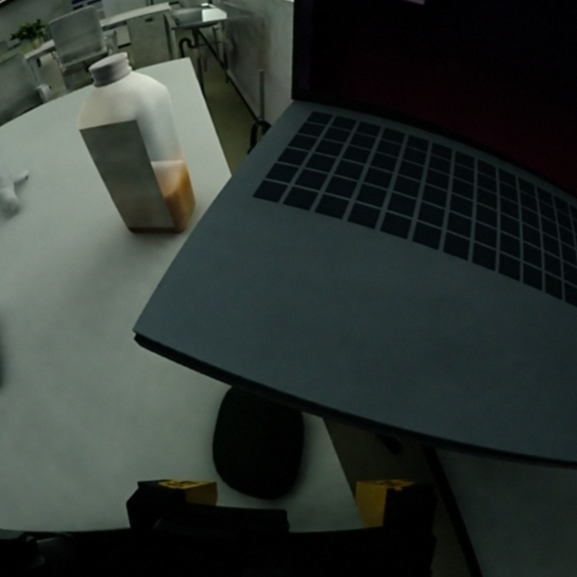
Give the depth of the white bottle at x=157, y=173 relative to the camera. Write numbers in words.
Answer:
twenty-eight centimetres
the camera and the spot at pixel x=328, y=96 less than 50 centimetres apart?
Answer:
yes
Measure the straight-line distance from the white bottle at x=157, y=173 to the spot at pixel x=322, y=87. Write numbers in words.
Answer:
eighteen centimetres
From this vantage point, how far off is the spot at pixel x=538, y=245? Write numbers in words.
Answer:
seventeen centimetres
